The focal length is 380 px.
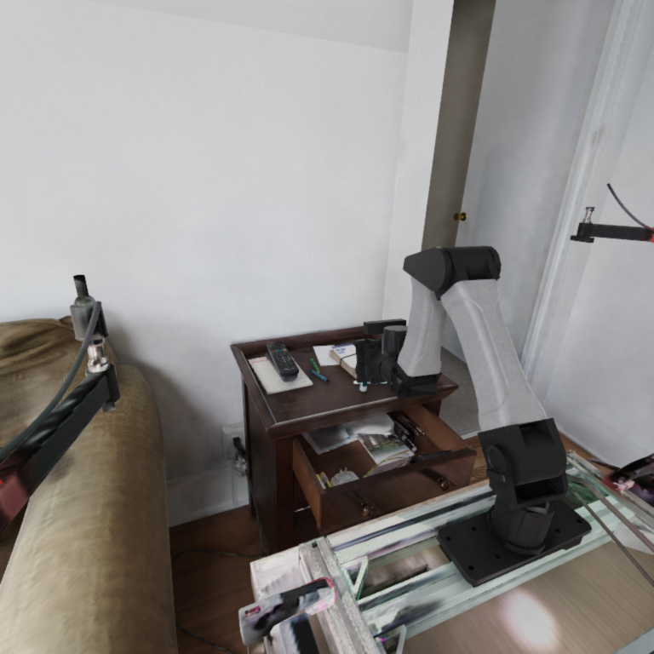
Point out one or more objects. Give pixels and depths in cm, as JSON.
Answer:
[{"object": "black remote control", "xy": [278, 358], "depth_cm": 102.4}, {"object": "cream booklet", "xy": [260, 367], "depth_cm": 107.8}]

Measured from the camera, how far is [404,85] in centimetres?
110.4

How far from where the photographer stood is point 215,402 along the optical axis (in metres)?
1.255

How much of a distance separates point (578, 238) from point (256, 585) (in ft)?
2.746

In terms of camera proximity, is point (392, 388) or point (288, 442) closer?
point (392, 388)

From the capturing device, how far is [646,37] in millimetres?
1356

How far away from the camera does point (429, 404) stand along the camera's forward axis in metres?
1.007

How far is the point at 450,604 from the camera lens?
43.2cm

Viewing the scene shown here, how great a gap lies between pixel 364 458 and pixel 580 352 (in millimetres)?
1385

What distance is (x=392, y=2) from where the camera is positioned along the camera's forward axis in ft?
3.313

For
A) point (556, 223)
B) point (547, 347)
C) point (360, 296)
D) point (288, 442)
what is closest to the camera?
point (288, 442)

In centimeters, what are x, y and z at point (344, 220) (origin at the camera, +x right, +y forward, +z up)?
(5.4, 118.8, 33.1)

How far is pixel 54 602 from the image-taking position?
440 millimetres

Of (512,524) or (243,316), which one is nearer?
(512,524)

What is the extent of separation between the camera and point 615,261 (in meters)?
1.585

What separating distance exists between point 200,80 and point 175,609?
4.680ft

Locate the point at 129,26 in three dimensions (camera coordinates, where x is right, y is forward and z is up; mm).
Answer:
(-426, 827, 646)

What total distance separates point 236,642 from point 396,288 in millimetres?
1155
